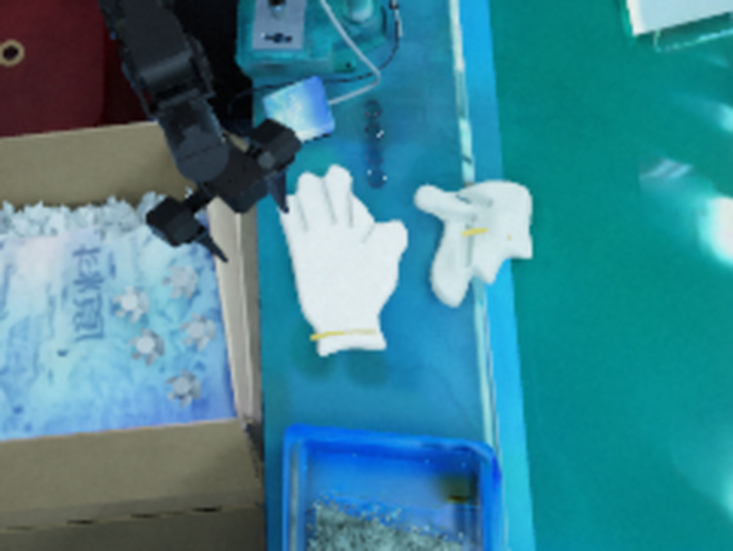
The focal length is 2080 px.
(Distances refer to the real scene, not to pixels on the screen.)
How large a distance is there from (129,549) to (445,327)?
67.1cm

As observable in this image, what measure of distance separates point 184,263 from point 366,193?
284 millimetres

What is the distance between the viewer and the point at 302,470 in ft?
7.81

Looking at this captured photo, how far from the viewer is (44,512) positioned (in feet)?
8.86

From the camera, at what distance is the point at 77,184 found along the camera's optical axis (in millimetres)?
2707

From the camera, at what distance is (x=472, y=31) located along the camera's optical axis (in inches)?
102.57

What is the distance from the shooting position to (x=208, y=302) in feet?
8.66

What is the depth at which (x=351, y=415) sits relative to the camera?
2420mm

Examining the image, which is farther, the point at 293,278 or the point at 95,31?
the point at 95,31

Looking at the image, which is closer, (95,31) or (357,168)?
(357,168)

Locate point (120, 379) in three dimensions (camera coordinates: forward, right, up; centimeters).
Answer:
(261.8, -31.1, -13.0)

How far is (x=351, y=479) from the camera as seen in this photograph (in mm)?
2385

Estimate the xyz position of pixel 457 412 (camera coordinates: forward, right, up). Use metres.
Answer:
(2.410, 0.105, -0.158)

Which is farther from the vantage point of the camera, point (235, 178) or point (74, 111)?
point (74, 111)

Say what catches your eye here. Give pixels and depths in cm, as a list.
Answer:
- green bench press (317, 28): 258.3 cm

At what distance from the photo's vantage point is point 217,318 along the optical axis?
2.63 m

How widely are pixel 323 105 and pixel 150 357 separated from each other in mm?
386

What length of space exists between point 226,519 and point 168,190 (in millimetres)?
444
